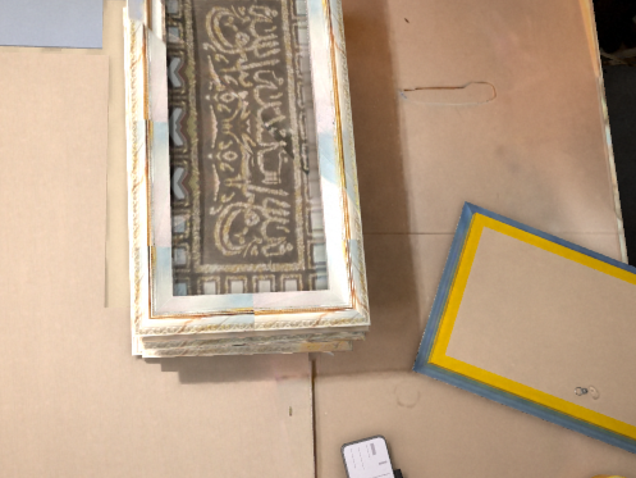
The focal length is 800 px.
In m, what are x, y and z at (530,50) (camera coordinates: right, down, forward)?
(0.357, -0.316, 1.336)

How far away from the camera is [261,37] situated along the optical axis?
106.0 centimetres

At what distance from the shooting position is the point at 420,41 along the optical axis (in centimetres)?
130.9

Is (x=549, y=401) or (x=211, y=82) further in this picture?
(x=549, y=401)

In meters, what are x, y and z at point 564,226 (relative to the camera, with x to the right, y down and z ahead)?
(0.394, -0.020, 1.267)

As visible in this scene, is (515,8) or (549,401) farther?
(515,8)

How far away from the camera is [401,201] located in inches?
48.64

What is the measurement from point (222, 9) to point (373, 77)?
31.2 centimetres

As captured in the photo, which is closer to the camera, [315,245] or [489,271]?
[315,245]

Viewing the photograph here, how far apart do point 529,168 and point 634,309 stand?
0.273 meters

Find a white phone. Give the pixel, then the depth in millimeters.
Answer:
[367, 464], 1109 millimeters

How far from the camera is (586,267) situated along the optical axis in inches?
48.30

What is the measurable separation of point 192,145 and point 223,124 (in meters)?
0.048

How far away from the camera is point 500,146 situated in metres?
1.284

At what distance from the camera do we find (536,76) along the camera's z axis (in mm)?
1326

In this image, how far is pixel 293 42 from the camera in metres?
1.065

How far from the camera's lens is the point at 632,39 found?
7.453ft

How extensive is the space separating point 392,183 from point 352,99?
5.95 inches

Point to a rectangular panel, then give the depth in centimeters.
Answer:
(585, 323), 120.4 centimeters
